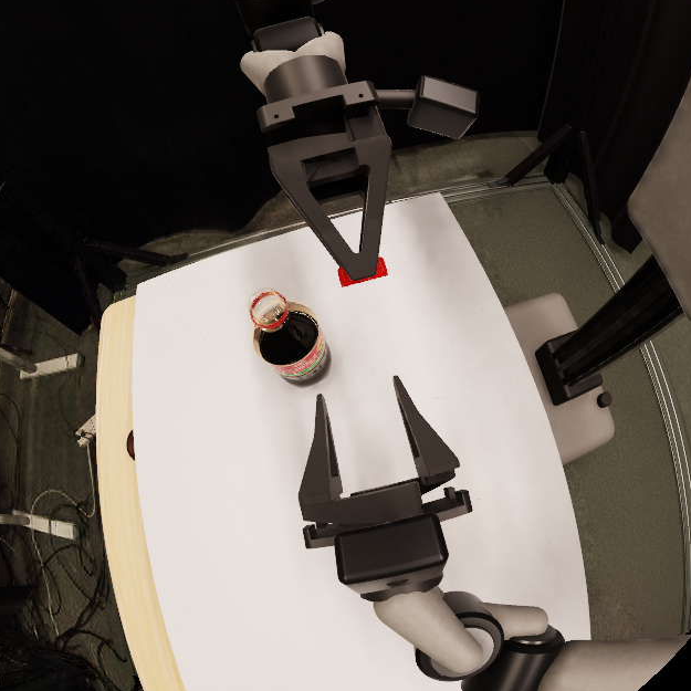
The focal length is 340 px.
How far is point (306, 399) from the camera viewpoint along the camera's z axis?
0.378m

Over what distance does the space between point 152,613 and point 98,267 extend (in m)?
1.308

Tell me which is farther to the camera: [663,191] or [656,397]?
[656,397]

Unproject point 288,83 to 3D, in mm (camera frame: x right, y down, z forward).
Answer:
(-31, -156, 160)

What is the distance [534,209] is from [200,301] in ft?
4.551

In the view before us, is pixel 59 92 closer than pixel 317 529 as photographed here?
No

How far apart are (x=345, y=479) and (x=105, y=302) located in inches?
60.24

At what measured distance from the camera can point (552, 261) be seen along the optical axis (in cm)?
114.0

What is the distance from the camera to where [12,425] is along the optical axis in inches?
45.03

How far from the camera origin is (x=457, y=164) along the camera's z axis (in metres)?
1.365

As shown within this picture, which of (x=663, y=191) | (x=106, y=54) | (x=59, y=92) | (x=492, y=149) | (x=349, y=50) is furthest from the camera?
(x=492, y=149)

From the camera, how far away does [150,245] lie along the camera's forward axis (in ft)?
4.617

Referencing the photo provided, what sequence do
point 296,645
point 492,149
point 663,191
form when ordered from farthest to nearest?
1. point 492,149
2. point 296,645
3. point 663,191

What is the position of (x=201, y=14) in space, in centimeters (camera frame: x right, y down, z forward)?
(-39.1, -94.1, 57.9)

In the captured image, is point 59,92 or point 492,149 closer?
point 59,92

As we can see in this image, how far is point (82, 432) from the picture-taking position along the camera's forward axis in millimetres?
1049

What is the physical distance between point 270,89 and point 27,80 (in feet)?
3.827

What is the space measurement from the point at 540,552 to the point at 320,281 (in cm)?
42.1

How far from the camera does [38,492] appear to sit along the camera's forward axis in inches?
39.77

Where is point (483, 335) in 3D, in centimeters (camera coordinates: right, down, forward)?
(16.2, -0.9, 38.0)

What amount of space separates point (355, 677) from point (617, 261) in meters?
1.579

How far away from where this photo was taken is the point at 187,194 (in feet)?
3.601

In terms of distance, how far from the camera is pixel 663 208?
0.224 metres
